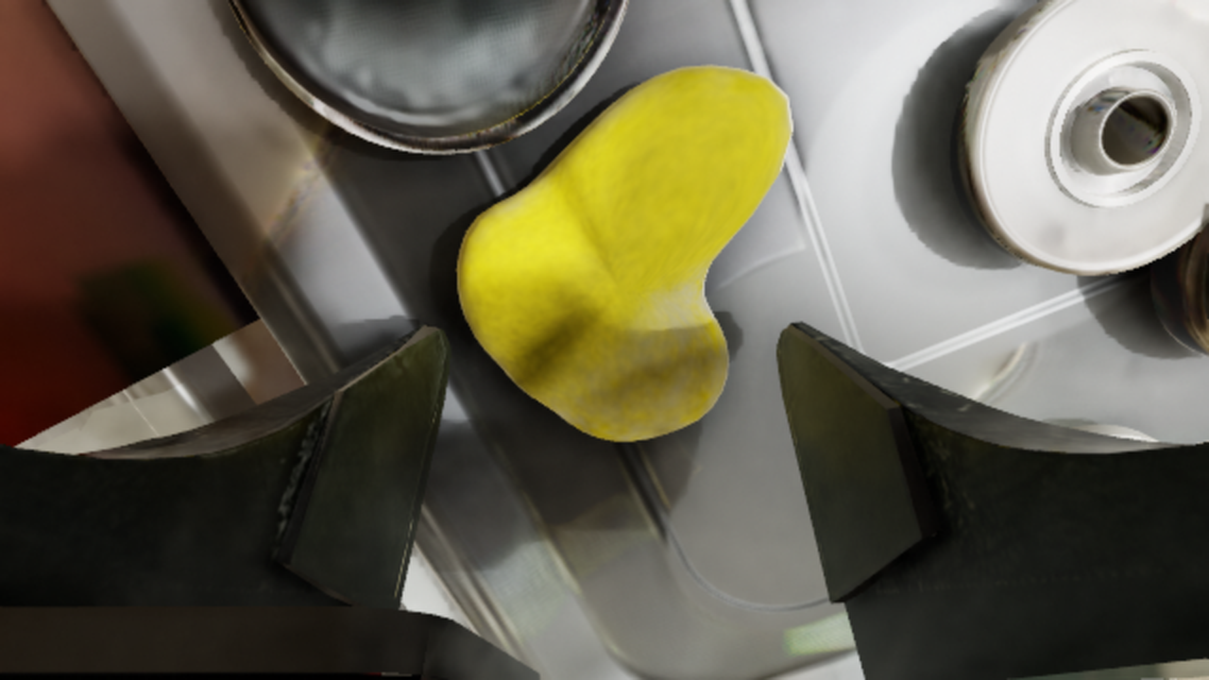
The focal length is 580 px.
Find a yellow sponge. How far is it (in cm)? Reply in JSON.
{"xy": [630, 276], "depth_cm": 14.7}
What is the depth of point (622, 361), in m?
0.153
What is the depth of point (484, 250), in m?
0.137
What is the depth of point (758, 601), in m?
0.199
